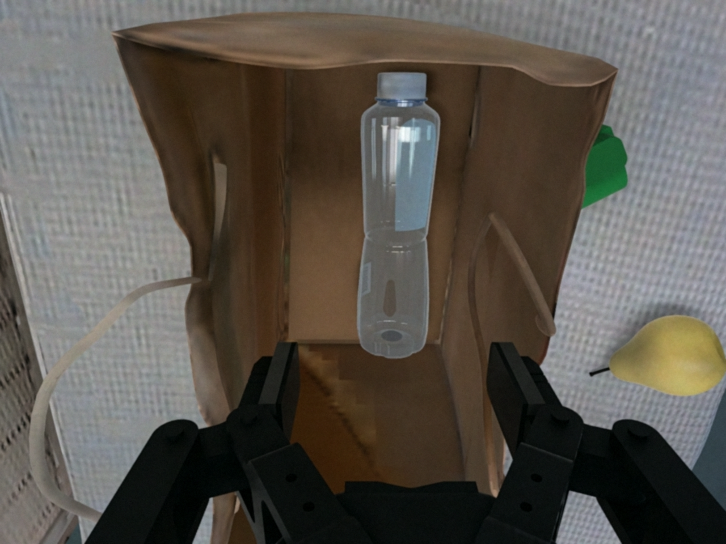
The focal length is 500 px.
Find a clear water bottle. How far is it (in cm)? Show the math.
Pixel: (400, 183)
Edge pixels: (395, 358), (400, 99)
Size in pixels = √((400 − 395)² + (358 − 99)²) = 259 px
True size ≈ 21.1 cm
Depth = focal length × true size / size in pixels = 500 × 21.1 / 259 = 40.7 cm
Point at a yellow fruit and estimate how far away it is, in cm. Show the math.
Pixel: (697, 368)
Edge pixels: (653, 389), (670, 315)
Size in pixels = √((670 − 653)² + (389 − 315)²) = 76 px
True size ≈ 7.0 cm
Depth = focal length × true size / size in pixels = 500 × 7.0 / 76 = 46.1 cm
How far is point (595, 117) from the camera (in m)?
0.177
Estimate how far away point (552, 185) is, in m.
0.218
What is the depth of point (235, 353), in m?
0.264
